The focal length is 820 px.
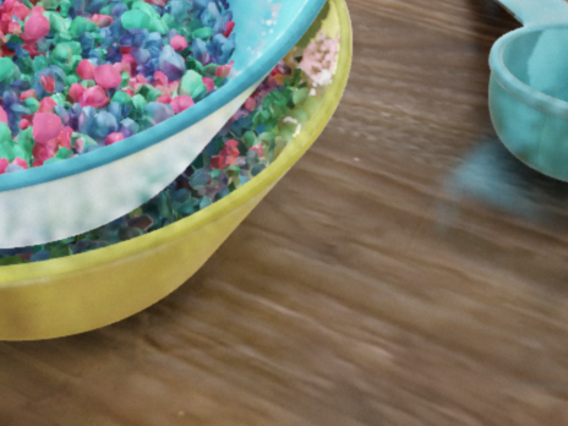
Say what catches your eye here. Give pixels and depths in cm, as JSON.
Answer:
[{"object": "yellow green bowl", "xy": [115, 280], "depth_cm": 17.2}]

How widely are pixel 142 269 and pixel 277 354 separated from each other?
6.4 centimetres

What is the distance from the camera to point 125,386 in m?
0.213

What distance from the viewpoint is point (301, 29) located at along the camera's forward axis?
16.8 cm

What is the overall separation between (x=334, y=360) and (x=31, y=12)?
0.131 meters

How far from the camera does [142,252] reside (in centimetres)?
15.9

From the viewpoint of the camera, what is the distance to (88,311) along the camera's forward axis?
191mm

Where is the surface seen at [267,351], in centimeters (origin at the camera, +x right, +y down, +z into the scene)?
(-0.5, 3.7, 22.5)

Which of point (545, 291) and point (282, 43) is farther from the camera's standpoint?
point (545, 291)

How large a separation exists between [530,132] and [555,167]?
13mm

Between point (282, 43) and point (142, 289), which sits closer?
point (282, 43)

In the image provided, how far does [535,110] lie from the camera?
0.250 meters

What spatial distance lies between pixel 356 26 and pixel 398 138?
0.066 metres

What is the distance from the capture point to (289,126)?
0.709 ft

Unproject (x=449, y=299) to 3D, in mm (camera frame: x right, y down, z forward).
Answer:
(46, 24, 243)

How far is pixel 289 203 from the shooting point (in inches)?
10.36

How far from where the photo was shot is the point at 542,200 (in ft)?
0.897

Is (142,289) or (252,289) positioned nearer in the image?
(142,289)
